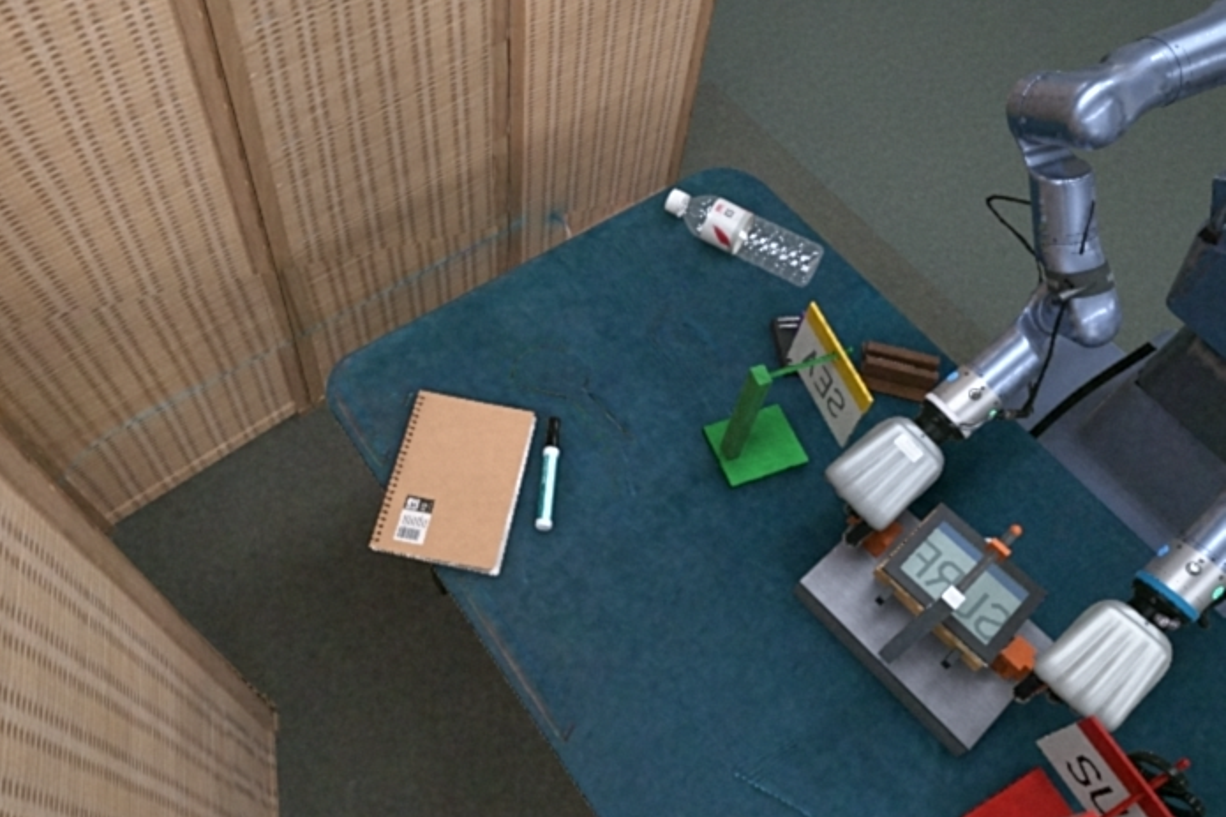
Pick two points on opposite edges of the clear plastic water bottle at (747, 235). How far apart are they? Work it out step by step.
True size ≈ 20.7 cm
Edges: (681, 204), (816, 269)
Apparent size = √((816 − 681)² + (269 − 204)²) = 150 px
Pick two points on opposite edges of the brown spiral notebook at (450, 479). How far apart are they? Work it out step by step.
True size ≈ 15.0 cm
Edges: (395, 466), (516, 496)
Apparent size = √((516 − 395)² + (496 − 466)²) = 125 px
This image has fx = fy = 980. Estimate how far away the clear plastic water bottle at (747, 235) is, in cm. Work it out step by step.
Depth = focal length × true size / apparent size = 980 × 20.7 / 150 = 135.2 cm
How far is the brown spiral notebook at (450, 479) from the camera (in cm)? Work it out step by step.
Depth = focal length × true size / apparent size = 980 × 15.0 / 125 = 117.6 cm
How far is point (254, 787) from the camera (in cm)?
148.7
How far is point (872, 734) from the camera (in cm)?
103.1
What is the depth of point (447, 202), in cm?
185.9
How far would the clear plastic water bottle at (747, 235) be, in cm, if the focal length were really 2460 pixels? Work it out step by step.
Depth = focal length × true size / apparent size = 2460 × 20.7 / 150 = 339.5 cm
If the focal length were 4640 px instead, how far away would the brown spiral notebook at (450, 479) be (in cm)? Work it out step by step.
Depth = focal length × true size / apparent size = 4640 × 15.0 / 125 = 556.8 cm
